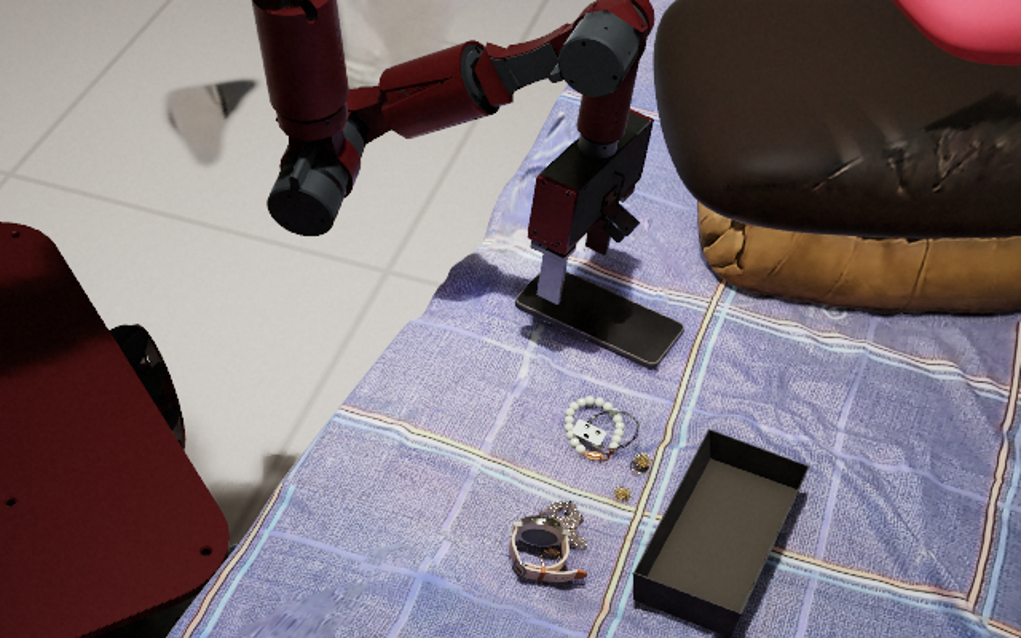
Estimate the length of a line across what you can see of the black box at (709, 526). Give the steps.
Actual size ≈ 10.2 cm
Opposite edges: (667, 507), (768, 554)
Size in pixels = sqrt((768 - 667)^2 + (554 - 507)^2) = 111 px
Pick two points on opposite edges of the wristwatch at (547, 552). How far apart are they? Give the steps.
Actual size ≈ 5.7 cm
Opposite edges: (547, 516), (547, 582)
Size in pixels = 582 - 516 = 66 px
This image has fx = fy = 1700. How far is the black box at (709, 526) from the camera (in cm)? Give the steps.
Distance from the camera = focal length * actual size / size in pixels = 1700 * 10.2 / 111 = 156.2 cm
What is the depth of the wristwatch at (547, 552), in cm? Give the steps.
Distance from the camera = focal length * actual size / size in pixels = 1700 * 5.7 / 66 = 146.8 cm
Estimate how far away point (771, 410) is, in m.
1.67
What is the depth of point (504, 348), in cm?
169.9
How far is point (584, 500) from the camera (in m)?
1.57
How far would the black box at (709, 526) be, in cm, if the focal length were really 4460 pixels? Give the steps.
Distance from the camera = focal length * actual size / size in pixels = 4460 * 10.2 / 111 = 409.8 cm
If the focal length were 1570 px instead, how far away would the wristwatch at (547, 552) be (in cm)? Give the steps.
Distance from the camera = focal length * actual size / size in pixels = 1570 * 5.7 / 66 = 135.6 cm
